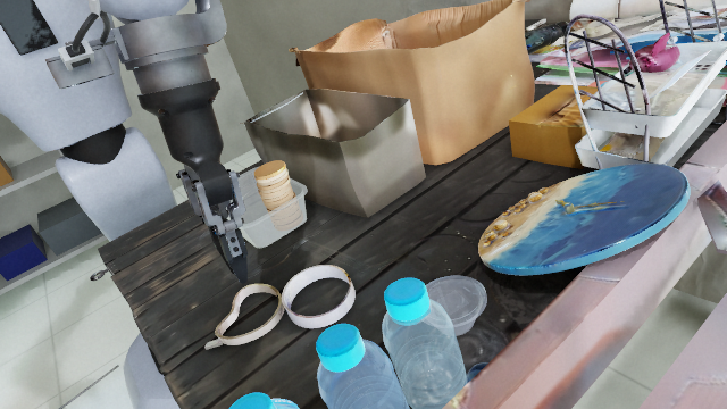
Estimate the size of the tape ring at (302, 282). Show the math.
Physical size ≈ 7.9 cm
Opposite edges: (287, 312), (350, 280)
Size in pixels = sqrt((350 - 287)^2 + (312 - 280)^2) = 71 px
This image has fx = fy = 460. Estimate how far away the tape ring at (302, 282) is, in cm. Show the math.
Depth = focal length * physical size / size in pixels = 460 * 7.9 / 71 = 51.2 cm
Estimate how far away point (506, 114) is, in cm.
77.6
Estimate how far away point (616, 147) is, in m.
0.56
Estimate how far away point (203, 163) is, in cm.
41.2
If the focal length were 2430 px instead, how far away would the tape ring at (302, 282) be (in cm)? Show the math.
Depth = focal length * physical size / size in pixels = 2430 * 7.9 / 71 = 270.4 cm
